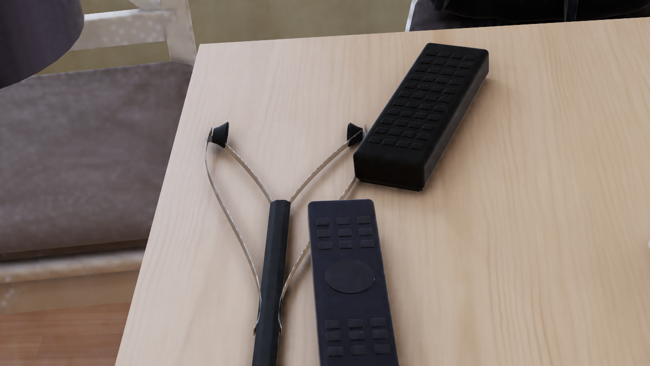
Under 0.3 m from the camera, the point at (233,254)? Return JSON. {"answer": false}
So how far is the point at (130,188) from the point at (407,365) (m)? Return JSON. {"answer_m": 0.66}
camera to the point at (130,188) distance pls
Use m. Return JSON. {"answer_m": 1.25}
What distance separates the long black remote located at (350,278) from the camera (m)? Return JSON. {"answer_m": 0.68}
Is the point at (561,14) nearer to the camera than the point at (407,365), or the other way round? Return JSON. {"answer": "point at (407,365)"}
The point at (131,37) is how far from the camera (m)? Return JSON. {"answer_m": 1.48}
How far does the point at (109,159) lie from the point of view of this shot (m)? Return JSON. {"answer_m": 1.29}
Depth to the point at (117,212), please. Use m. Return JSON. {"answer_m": 1.22}
